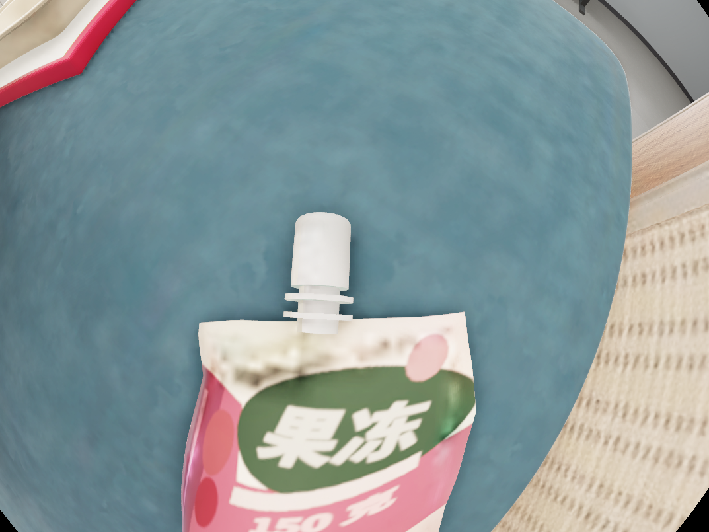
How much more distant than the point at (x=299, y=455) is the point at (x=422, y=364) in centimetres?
2.1 cm
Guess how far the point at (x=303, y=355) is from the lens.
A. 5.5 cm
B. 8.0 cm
B.
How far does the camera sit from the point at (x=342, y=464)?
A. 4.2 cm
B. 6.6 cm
B.
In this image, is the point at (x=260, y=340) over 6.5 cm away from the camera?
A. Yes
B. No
A.
